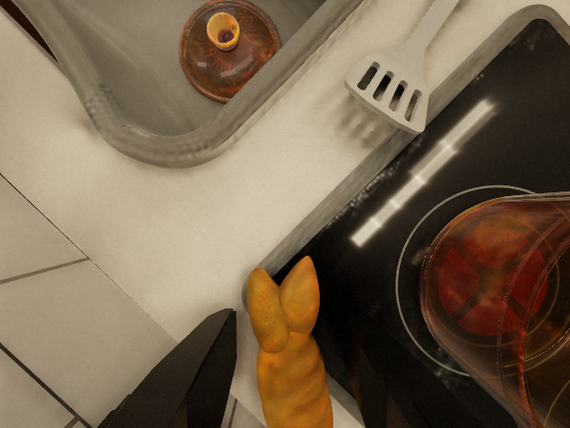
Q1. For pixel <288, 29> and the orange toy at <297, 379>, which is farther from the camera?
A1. Farther: pixel <288, 29>

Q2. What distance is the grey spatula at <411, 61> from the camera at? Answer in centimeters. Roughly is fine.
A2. It's 8 centimeters away.

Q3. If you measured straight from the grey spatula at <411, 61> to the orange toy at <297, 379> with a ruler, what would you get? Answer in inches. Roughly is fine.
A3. It comes to 6 inches.

